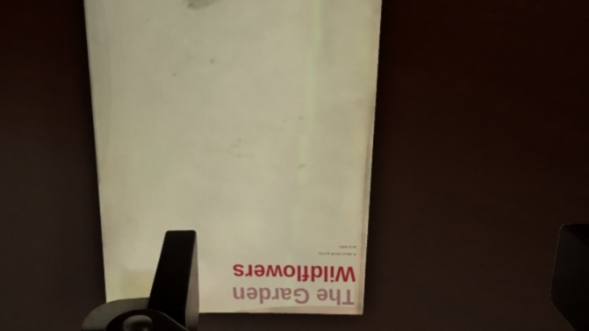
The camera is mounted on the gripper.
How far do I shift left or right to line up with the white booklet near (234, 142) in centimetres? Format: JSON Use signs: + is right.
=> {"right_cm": -3.3}
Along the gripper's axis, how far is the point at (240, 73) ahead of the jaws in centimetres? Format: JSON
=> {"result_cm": 12.3}
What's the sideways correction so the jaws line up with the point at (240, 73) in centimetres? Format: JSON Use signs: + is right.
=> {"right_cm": -3.0}
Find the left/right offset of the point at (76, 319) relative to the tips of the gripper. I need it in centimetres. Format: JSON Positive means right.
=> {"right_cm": -11.4}
